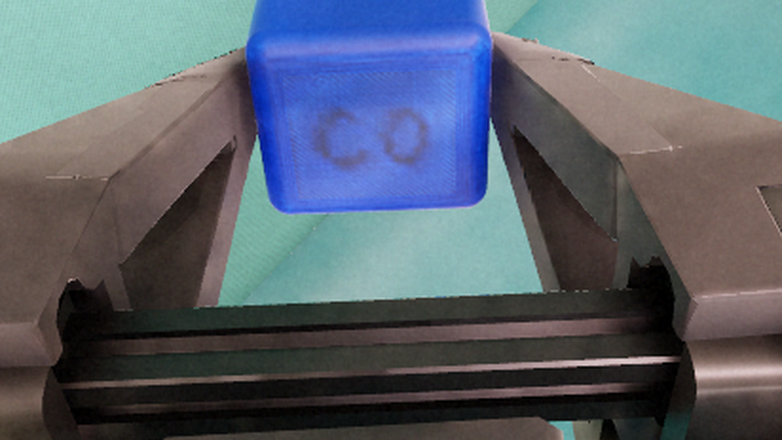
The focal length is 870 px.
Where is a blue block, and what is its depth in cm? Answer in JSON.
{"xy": [325, 65], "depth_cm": 14.1}
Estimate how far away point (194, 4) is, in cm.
32.7
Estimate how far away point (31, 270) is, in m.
0.087
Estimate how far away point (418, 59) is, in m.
0.140
